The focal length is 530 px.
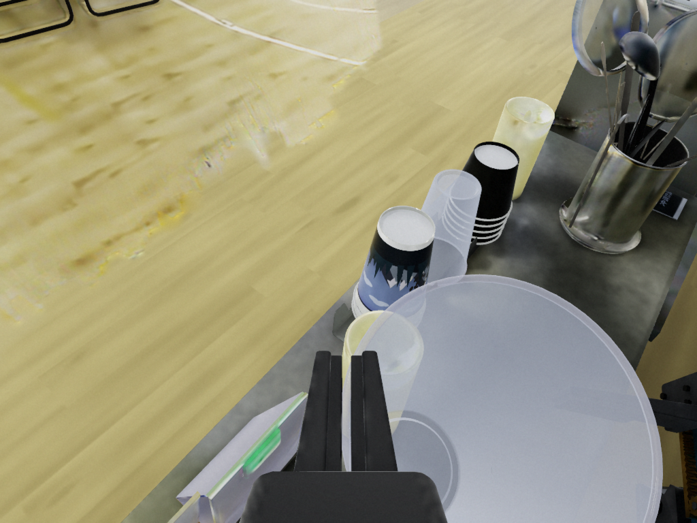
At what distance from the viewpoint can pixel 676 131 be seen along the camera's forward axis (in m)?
0.629

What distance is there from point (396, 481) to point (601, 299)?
0.752 meters

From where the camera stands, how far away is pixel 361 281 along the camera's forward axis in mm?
619

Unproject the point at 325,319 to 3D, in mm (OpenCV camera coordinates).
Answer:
(-29, 74, 669)

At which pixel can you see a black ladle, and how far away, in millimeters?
[632,51], 632 millimeters

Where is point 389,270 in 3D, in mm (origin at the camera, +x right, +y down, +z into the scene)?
(44, 10, 566)

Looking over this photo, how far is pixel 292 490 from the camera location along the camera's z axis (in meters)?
0.063

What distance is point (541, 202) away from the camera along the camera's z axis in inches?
33.87

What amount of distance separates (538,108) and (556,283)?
0.868ft

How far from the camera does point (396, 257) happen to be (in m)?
0.550

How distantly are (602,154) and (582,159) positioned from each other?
22.8cm

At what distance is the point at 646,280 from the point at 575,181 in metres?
0.223

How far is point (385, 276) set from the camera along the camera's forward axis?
573 millimetres

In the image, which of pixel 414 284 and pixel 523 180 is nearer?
pixel 414 284

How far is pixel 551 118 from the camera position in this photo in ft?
2.503

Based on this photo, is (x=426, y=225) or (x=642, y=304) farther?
(x=642, y=304)

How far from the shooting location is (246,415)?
576 mm

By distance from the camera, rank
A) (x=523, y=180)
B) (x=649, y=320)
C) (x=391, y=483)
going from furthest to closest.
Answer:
(x=523, y=180) > (x=649, y=320) > (x=391, y=483)
